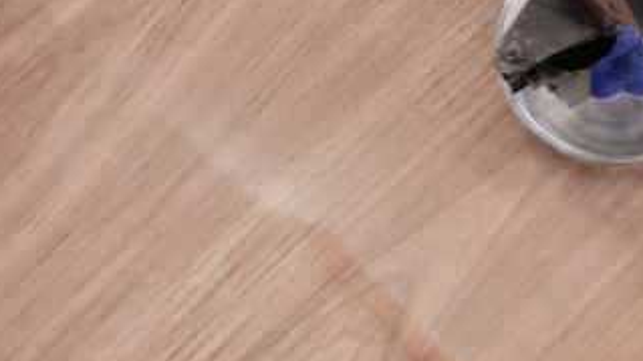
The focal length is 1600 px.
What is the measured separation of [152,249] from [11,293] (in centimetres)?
6.2

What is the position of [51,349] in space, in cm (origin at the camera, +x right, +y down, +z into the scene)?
(-11.1, 7.0, 67.5)

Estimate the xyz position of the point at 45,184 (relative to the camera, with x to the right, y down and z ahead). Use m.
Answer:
(-0.117, 0.002, 0.693)

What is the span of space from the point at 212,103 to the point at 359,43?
68 mm

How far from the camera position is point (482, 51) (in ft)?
2.213

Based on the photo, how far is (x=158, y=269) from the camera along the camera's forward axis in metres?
0.676

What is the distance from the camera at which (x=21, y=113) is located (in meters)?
0.703

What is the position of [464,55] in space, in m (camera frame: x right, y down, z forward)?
(0.061, -0.053, 0.676)

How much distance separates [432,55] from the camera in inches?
26.69

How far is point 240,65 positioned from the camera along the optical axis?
0.691 m

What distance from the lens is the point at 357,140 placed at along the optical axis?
675mm

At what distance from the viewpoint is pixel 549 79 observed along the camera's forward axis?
58.4 centimetres

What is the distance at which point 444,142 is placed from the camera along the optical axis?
0.668 meters

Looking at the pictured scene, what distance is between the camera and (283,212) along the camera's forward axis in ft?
2.206

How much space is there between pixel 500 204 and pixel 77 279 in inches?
7.07
